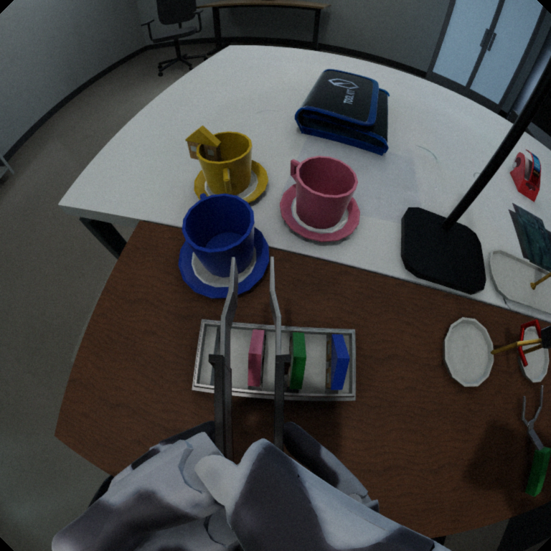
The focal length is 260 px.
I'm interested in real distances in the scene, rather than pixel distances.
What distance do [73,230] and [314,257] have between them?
153.6 centimetres

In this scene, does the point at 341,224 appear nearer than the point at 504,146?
No

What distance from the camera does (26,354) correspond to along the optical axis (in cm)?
86.0

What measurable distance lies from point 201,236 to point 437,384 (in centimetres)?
27.8

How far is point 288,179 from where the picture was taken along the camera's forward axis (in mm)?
321

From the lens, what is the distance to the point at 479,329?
0.229m

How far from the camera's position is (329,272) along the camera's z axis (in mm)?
262

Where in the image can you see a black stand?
[432,258]

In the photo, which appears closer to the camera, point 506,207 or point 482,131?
point 506,207

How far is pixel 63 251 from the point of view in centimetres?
112.5

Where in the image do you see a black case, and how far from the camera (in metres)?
(343, 118), 0.317 metres

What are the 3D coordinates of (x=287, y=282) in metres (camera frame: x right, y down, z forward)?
(0.012, 0.007, 0.256)

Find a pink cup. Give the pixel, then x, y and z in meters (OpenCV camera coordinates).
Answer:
[321, 189], at (0.053, -0.102, 0.293)

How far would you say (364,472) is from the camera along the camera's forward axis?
0.577 feet

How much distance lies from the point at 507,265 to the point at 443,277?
14.6 centimetres

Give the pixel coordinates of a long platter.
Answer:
[514, 285]

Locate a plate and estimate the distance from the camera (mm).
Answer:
(461, 348), 222 mm

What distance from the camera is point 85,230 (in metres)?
1.185

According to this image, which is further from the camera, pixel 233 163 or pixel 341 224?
pixel 341 224

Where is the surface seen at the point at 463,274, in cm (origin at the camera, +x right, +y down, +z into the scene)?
(22.1, -0.1, 25.3)

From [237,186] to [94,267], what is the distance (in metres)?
1.169

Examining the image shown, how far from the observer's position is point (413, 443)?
185 millimetres
